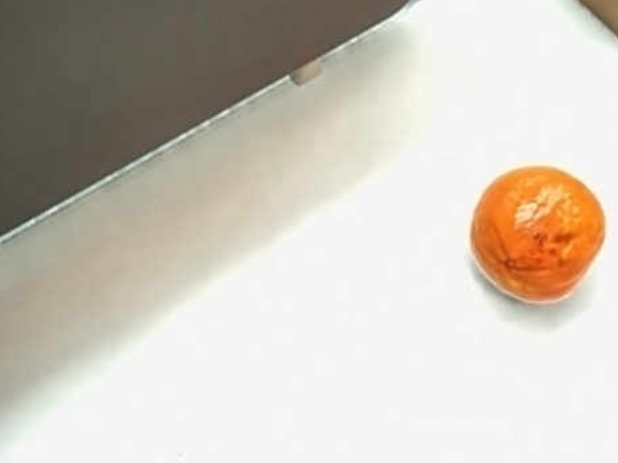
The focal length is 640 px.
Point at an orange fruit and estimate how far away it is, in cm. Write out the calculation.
Location: (530, 233)
Opposite edges: (505, 292), (566, 171)
Apparent span = sqrt((566 - 505)**2 + (292 - 171)**2) = 136 px
Real span ~ 7.5 cm
Distance from the camera = focal length * real span / apparent span = 640 * 7.5 / 136 = 35.3 cm
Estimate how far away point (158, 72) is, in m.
0.372
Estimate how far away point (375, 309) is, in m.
0.387
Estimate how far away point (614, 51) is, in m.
0.473
